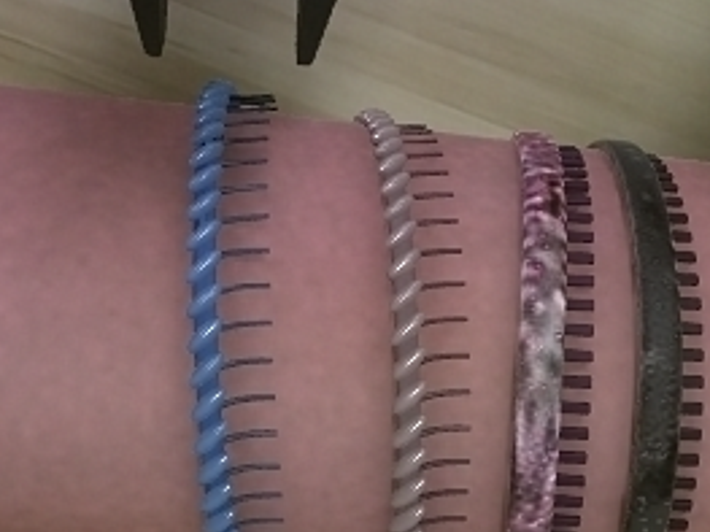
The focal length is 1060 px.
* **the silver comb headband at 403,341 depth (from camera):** 22.3 cm
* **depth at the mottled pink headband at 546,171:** 24.5 cm
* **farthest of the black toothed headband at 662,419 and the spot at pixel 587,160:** the spot at pixel 587,160
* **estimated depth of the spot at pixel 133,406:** 22.6 cm
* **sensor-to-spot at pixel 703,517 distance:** 24.0 cm
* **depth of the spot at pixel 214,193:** 22.8 cm
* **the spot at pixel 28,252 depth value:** 22.5 cm
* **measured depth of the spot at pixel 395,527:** 23.3 cm
